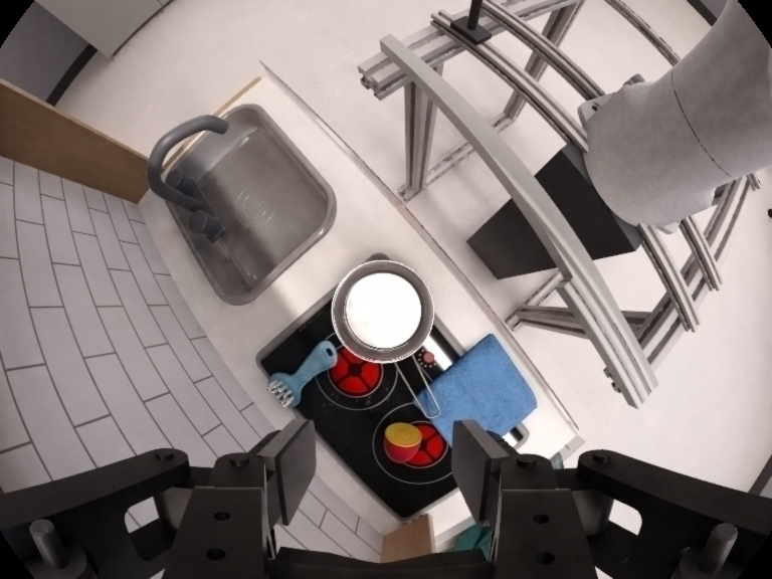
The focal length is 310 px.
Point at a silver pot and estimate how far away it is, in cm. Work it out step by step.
Pixel: (380, 300)
Edge pixels: (341, 343), (427, 338)
Size in the image = sqrt((427 - 341)**2 + (343 - 338)**2) = 86 px
Physical size ~ 8.3 cm
Distance from the camera = focal length * physical size / size in the image = 310 * 8.3 / 86 = 29.9 cm
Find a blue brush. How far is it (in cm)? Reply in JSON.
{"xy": [283, 389], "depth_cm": 31.6}
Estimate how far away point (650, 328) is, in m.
0.30
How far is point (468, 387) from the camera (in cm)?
31.4
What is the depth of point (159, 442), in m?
0.18
